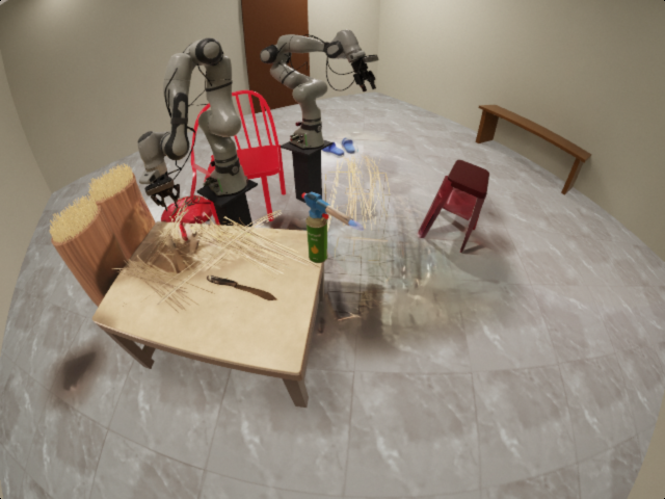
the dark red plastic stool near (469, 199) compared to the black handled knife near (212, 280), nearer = black handled knife
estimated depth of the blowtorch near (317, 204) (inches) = 31.9
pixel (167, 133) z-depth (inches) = 36.5
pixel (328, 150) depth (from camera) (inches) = 96.5
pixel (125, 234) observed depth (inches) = 42.6
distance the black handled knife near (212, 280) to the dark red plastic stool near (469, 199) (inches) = 58.7
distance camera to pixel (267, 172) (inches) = 58.3
